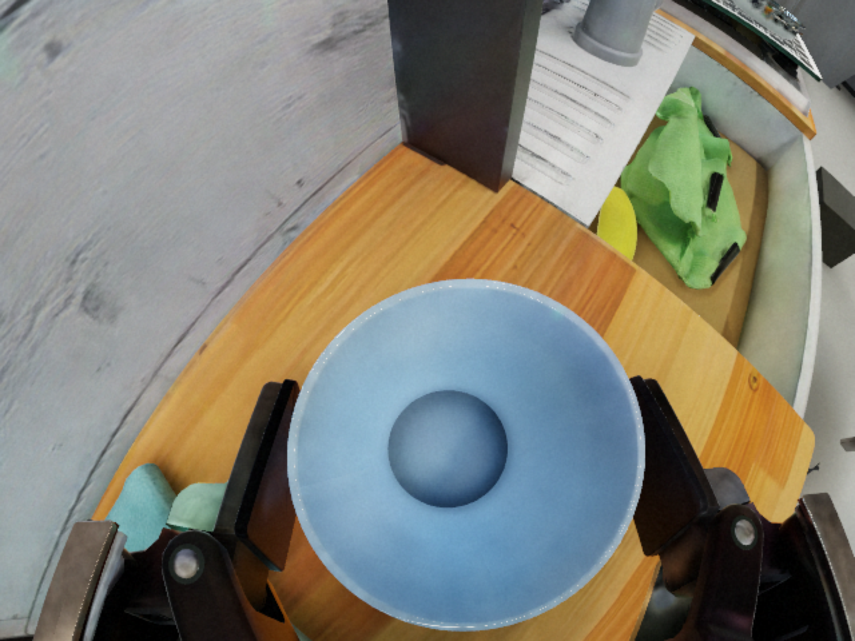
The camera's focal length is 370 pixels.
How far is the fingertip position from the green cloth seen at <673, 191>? 211 millimetres.
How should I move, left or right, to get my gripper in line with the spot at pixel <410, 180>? Left.
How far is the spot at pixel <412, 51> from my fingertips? 104 millimetres.
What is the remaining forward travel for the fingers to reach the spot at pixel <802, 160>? 176 millimetres.
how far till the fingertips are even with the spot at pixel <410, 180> 81 millimetres.
